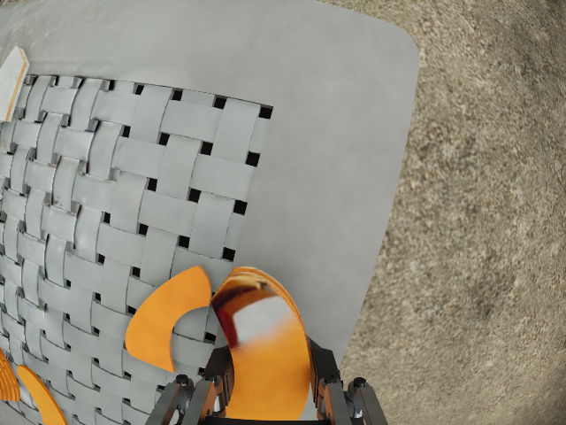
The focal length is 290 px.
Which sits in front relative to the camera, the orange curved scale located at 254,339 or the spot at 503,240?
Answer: The orange curved scale located at 254,339
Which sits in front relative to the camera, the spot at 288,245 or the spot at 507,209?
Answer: The spot at 288,245
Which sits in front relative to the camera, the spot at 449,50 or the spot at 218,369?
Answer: The spot at 218,369
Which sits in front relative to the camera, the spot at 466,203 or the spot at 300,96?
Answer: The spot at 300,96
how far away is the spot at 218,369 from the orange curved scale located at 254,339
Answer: About 2.4 centimetres
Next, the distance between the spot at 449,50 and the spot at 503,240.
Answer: About 48.0 centimetres
